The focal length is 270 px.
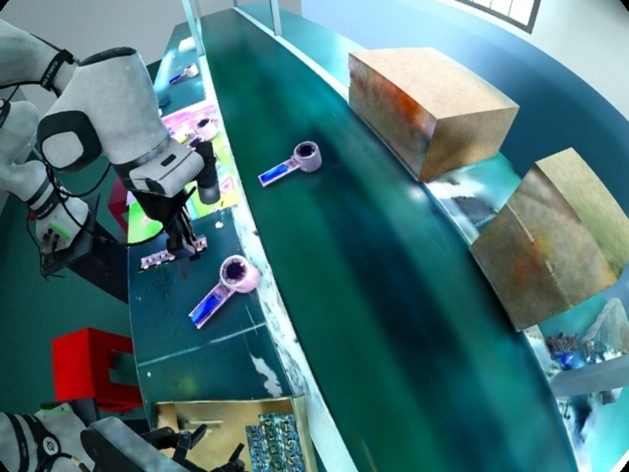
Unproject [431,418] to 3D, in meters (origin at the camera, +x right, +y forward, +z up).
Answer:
(0.199, 0.348, -0.310)

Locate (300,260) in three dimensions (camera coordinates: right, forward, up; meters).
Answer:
(-0.027, 0.522, -0.048)

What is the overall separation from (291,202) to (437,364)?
45.1 centimetres

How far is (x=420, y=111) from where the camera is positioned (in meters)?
0.478

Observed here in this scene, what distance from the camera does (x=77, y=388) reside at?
1.886ft

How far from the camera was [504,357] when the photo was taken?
0.383 metres

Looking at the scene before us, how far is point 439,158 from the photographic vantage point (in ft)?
1.811

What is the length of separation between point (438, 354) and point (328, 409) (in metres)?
0.214

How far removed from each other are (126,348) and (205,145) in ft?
3.400

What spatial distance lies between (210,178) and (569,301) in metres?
0.545

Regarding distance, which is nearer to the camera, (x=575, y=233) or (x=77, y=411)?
(x=575, y=233)

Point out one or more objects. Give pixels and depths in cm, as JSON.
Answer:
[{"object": "pink fan housing", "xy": [236, 274], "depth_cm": 44.6}, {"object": "circuit board strip", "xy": [271, 433], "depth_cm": 32.5}]

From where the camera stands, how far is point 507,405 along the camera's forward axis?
334mm

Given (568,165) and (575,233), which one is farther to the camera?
(568,165)

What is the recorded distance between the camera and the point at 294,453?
30.3cm

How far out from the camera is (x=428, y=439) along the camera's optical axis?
0.328m

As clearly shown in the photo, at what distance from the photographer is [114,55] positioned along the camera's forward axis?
0.561 feet

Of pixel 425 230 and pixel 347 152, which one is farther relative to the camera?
pixel 347 152
